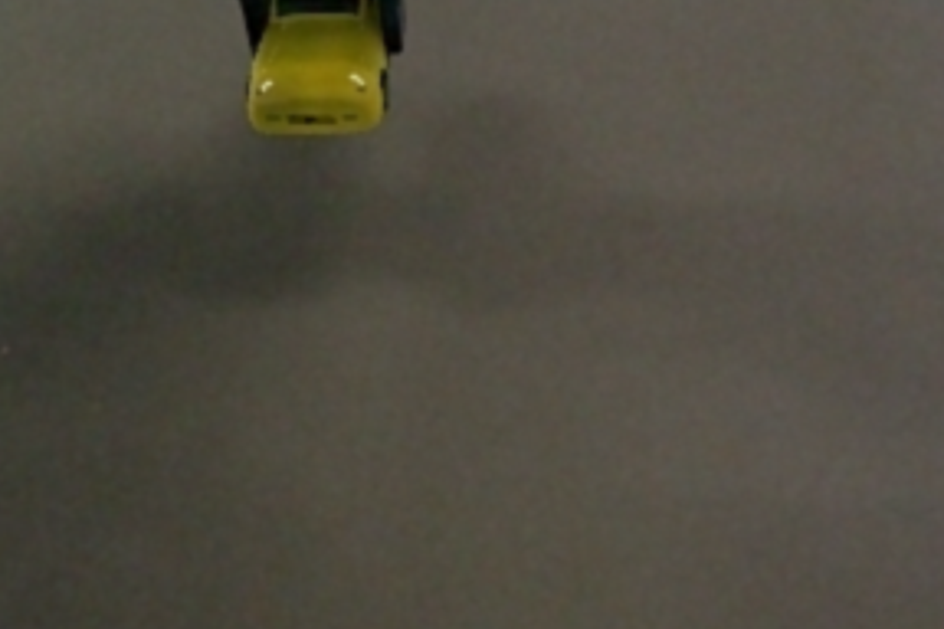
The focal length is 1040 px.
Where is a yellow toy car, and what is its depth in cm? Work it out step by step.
Location: (332, 44)
Edges: (265, 29), (380, 29)
Apparent span = 380 - 265 = 115 px
Real span ≈ 3.9 cm
Depth = focal length · real span / apparent span = 1040 · 3.9 / 115 = 35.3 cm
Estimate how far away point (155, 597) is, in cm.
28.7
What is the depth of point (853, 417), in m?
0.336
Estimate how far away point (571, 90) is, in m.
0.443
